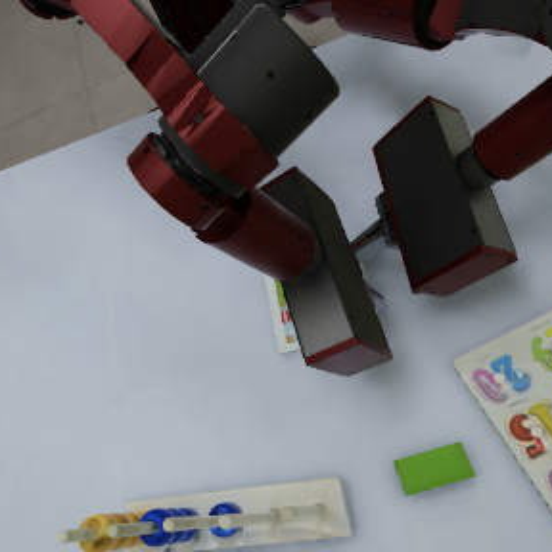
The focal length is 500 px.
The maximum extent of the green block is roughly 0.059 m.
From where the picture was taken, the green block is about 0.435 m away.
